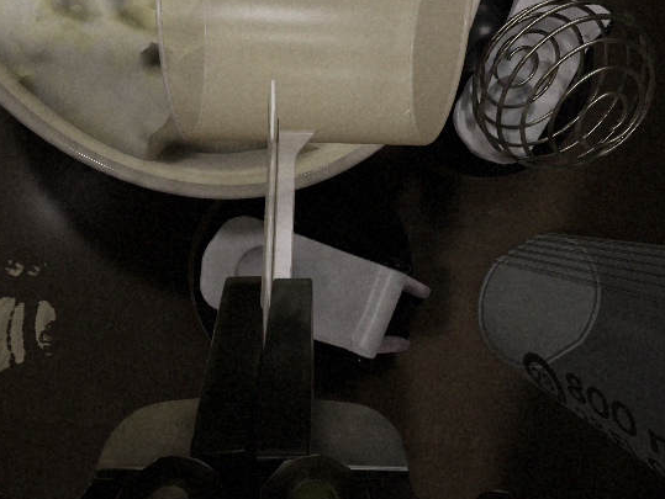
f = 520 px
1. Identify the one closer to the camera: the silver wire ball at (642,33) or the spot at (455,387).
the silver wire ball at (642,33)
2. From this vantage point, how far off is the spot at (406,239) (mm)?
223 millimeters
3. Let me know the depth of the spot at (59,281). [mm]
208 millimeters
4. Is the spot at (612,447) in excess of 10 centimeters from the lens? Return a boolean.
true
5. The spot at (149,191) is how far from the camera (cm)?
21.2 centimeters
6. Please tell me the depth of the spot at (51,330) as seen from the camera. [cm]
21.0 centimeters
